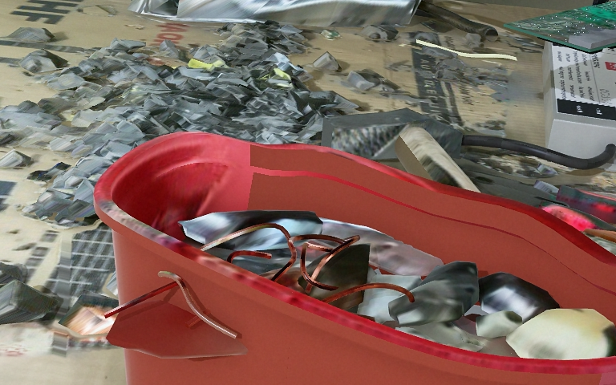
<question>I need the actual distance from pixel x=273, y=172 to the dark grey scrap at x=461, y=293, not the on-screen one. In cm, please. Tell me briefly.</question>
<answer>It comes to 10.5 centimetres.</answer>
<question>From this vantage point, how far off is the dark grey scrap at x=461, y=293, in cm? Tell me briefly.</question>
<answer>Maybe 34.0 centimetres.</answer>
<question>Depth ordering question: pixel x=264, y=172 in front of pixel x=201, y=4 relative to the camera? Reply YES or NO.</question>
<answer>YES</answer>
